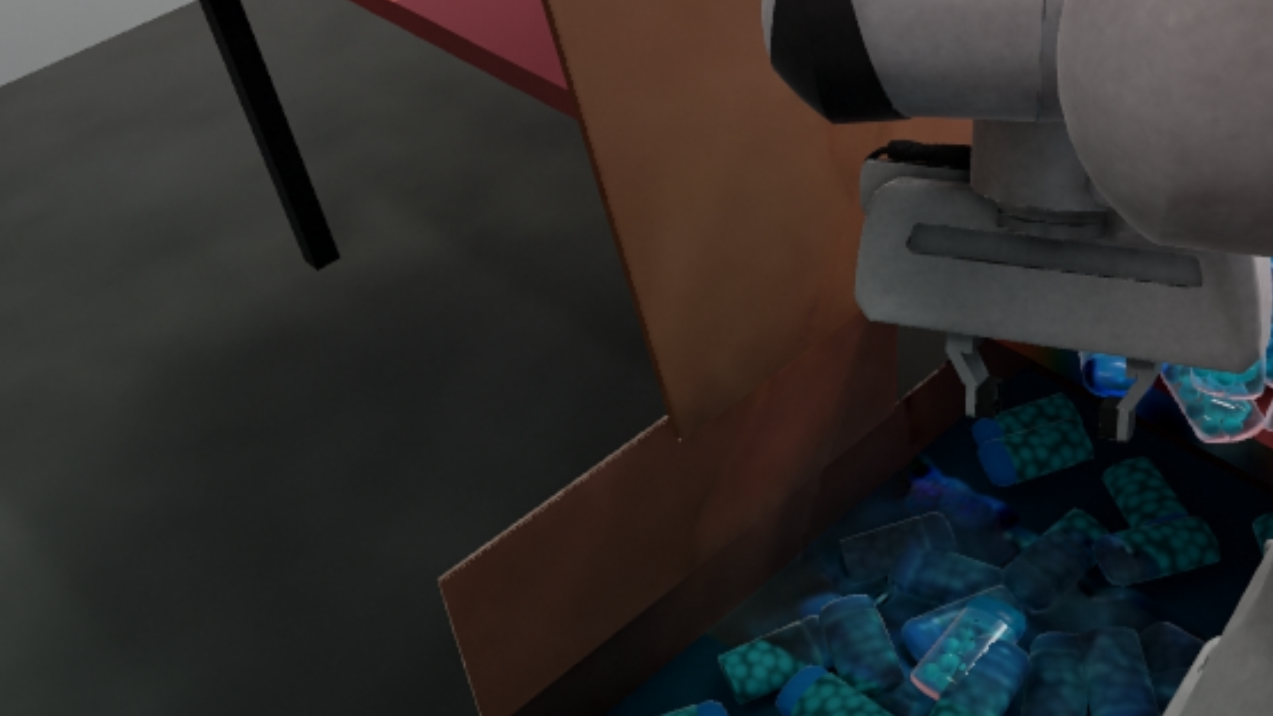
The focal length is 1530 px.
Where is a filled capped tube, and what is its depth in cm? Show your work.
Position in the image: (936, 678)
Edges: (914, 683), (997, 619)
Span in the image = √((997 − 914)² + (683 − 619)²) = 105 px
True span ≈ 5.9 cm
Distance = focal length × true span / span in the image = 1530 × 5.9 / 105 = 86.0 cm
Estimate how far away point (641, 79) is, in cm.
71.8
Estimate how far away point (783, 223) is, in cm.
81.4
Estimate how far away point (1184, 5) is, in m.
0.36
